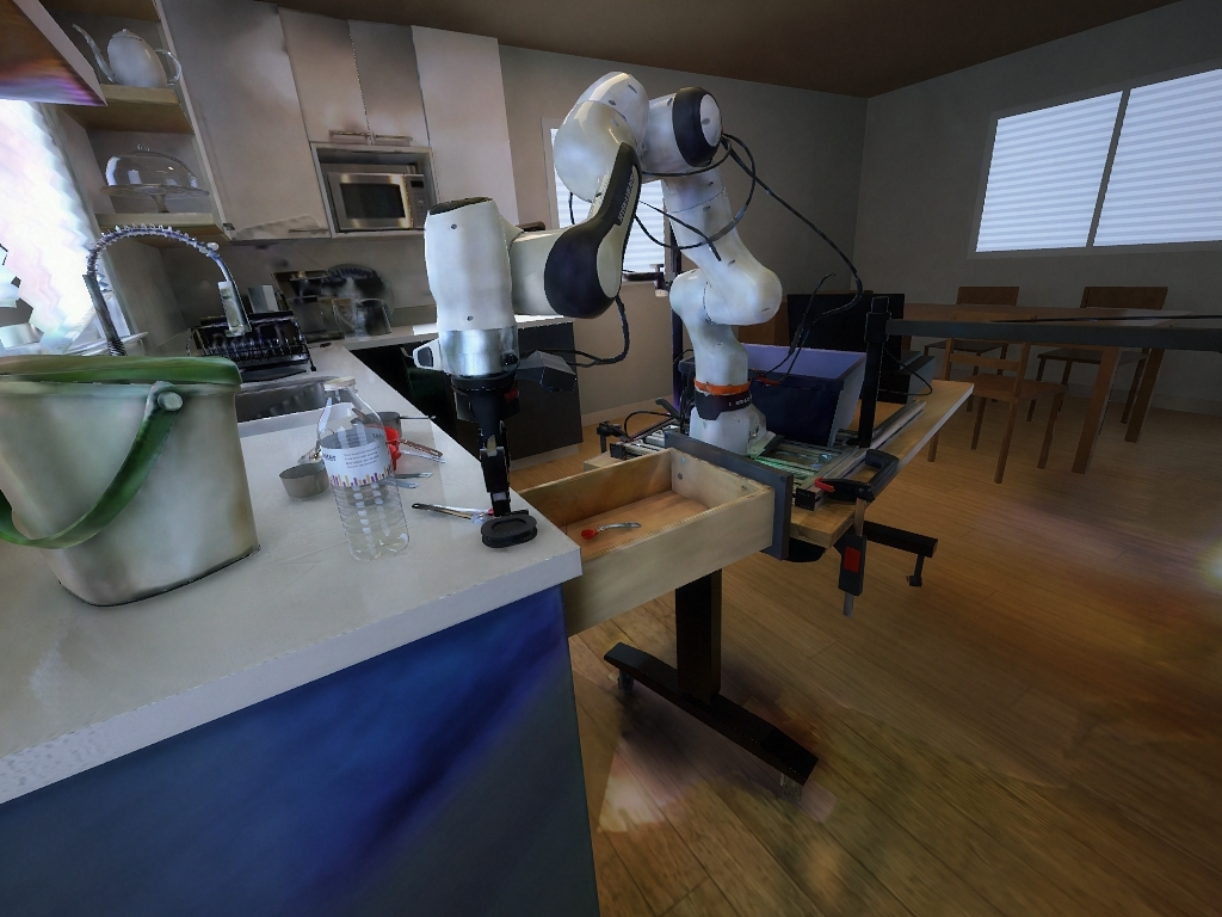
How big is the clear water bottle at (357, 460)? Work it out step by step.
Actual size ≈ 18.7 cm
Edges: (340, 389), (383, 561)
Size in pixels = sqrt((383 - 340)^2 + (561 - 389)^2) = 177 px
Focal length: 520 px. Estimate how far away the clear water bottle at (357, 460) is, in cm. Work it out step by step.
Depth = focal length * actual size / size in pixels = 520 * 18.7 / 177 = 54.9 cm
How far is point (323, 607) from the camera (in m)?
0.498
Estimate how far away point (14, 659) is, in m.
0.454
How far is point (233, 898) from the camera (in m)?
0.492
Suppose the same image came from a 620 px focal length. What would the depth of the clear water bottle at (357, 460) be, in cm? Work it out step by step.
Depth = focal length * actual size / size in pixels = 620 * 18.7 / 177 = 65.5 cm
